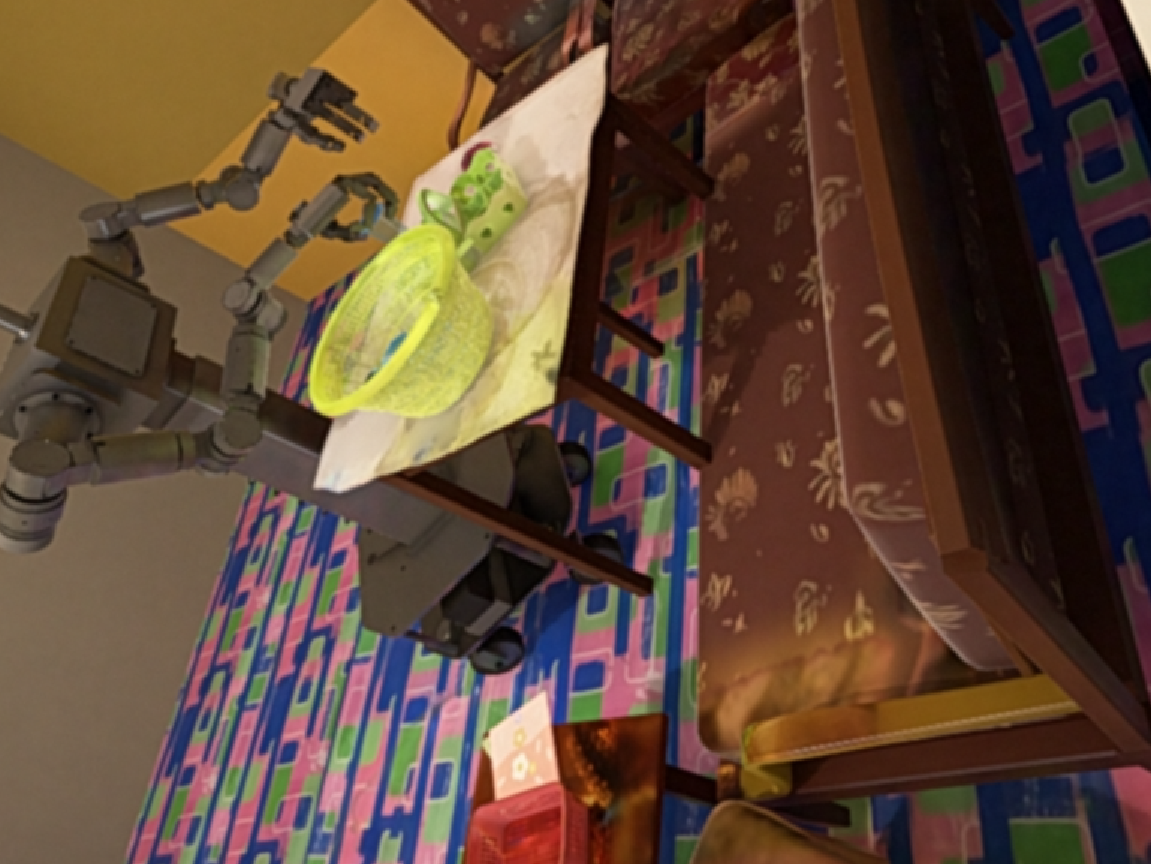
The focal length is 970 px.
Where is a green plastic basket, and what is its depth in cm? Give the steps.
Position in the image: (407, 238)
Opposite edges: (355, 408), (462, 266)
Size in pixels = √((462 − 355)² + (408 − 266)²) = 178 px
Real size ≈ 27.9 cm
Distance = focal length × real size ÷ size in pixels = 970 × 27.9 ÷ 178 = 152.0 cm
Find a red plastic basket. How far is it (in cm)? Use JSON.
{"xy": [559, 852], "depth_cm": 154.3}
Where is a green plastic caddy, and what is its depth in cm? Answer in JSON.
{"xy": [497, 186], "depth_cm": 187.8}
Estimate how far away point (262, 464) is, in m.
2.01
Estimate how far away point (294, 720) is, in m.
3.06
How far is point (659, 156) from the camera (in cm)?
203.3
